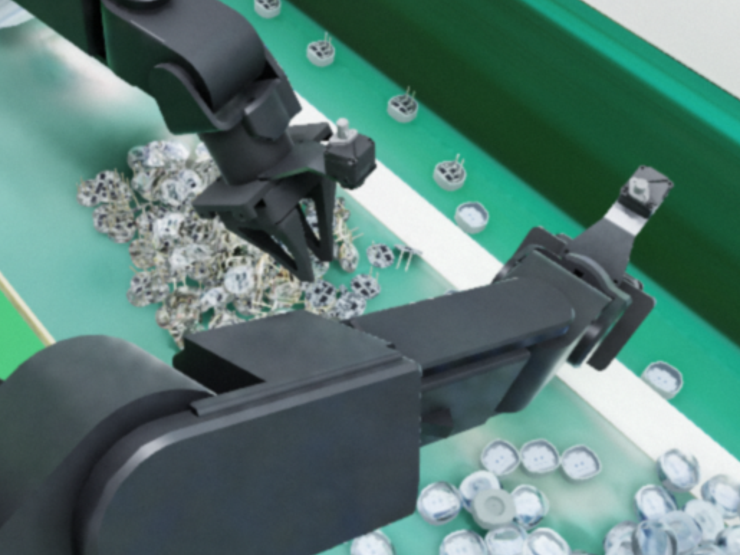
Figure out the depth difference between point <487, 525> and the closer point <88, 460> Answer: Approximately 28.2 cm
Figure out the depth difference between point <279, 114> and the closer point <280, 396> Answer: Approximately 23.6 cm
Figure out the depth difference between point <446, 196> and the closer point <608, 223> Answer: Approximately 17.1 cm
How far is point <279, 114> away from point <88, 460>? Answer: Approximately 33.1 cm
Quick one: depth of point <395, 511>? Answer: Approximately 39.5 cm
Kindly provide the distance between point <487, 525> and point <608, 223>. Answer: Approximately 23.0 cm
